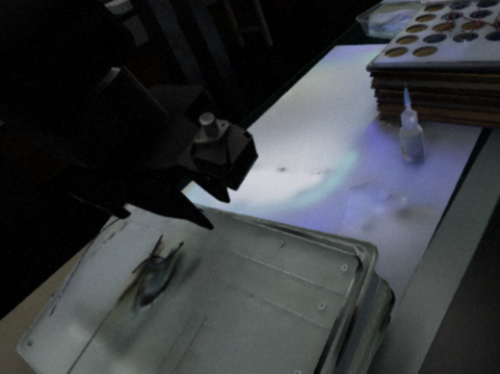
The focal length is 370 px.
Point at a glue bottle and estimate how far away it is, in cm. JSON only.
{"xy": [415, 142], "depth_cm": 47.6}
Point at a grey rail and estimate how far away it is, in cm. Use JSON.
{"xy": [415, 313], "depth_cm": 34.3}
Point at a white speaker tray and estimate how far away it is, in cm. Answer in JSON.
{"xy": [436, 55], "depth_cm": 48.6}
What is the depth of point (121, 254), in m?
0.365
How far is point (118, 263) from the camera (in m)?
0.358
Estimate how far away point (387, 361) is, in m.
0.319
